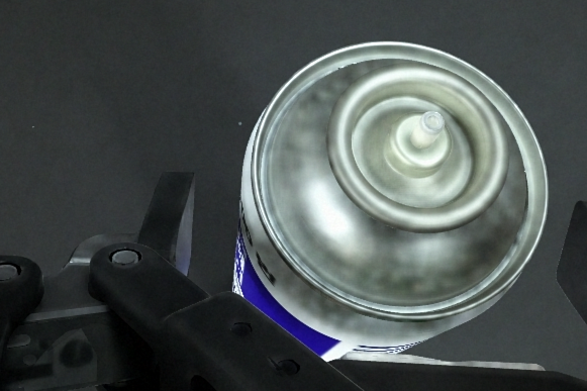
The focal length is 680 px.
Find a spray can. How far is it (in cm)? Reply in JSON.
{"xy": [433, 153], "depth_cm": 11.6}
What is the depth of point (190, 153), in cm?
31.2
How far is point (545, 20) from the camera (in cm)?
34.5
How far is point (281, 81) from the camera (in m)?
0.326
